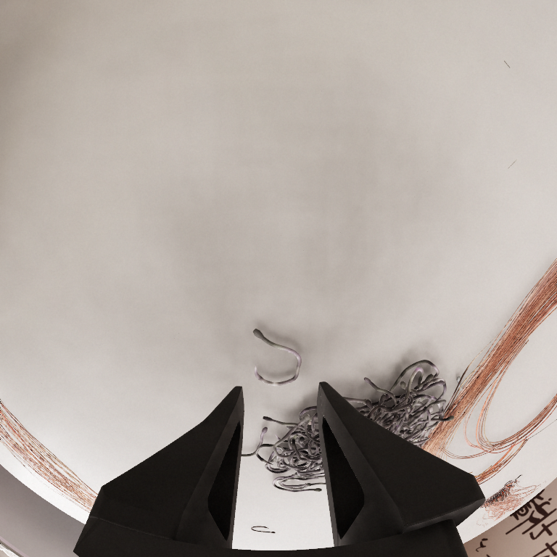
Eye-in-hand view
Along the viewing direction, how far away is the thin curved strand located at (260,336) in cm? Around 10.7 centimeters
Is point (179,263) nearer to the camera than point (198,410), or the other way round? Point (179,263)
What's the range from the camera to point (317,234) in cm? Around 9.8 centimeters
